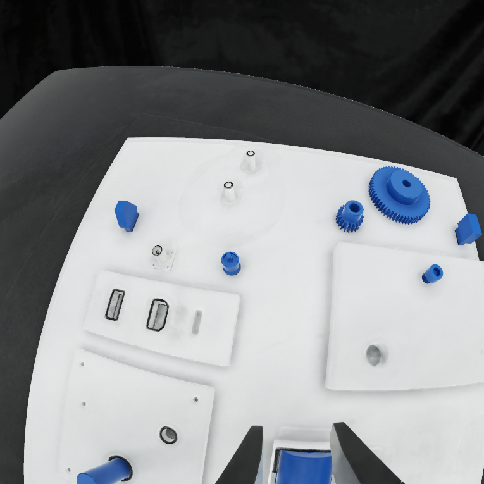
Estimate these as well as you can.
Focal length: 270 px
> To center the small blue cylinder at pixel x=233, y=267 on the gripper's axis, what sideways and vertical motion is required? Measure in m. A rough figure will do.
left: 0.04m, up: 0.03m
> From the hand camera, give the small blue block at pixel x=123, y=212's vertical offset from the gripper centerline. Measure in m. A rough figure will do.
up: 0.07m
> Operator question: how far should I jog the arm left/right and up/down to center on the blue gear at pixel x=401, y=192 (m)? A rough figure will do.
right: 0.10m, up: 0.08m
